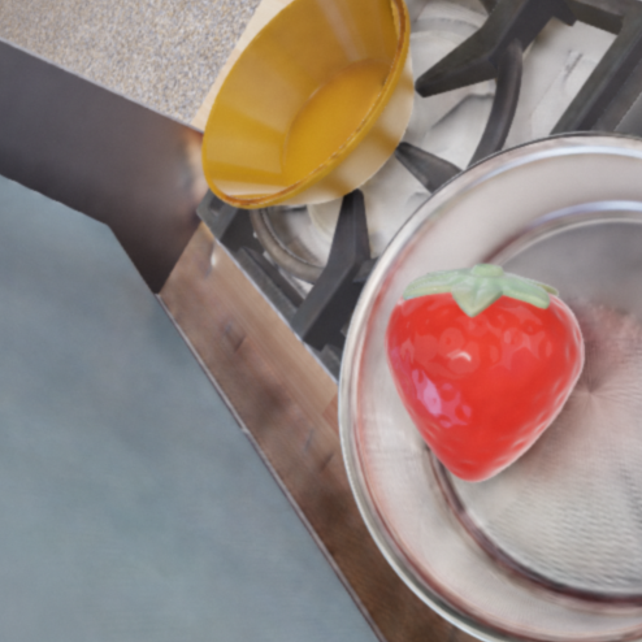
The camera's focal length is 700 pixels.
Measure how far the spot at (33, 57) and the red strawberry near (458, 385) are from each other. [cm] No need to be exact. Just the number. 21
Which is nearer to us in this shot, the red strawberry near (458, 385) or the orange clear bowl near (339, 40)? red strawberry
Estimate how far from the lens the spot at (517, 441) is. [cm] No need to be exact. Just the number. 14
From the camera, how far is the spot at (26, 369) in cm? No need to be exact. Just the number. 16
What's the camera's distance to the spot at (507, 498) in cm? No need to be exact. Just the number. 16
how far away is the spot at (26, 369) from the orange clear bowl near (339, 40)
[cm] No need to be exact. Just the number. 14
